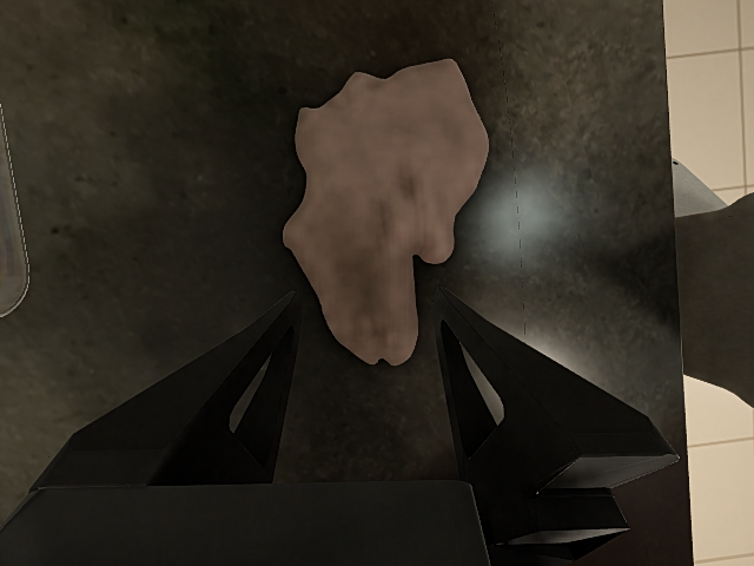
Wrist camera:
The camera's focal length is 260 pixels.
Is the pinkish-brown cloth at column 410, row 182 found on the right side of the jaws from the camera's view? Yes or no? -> yes
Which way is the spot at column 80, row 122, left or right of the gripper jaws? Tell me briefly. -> Left, I think.
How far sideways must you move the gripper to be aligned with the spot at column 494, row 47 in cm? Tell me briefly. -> My estimate is 9.5 cm right.
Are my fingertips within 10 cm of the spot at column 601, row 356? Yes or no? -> no
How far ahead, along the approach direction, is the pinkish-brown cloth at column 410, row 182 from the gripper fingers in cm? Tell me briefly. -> The pinkish-brown cloth at column 410, row 182: 9.0 cm.
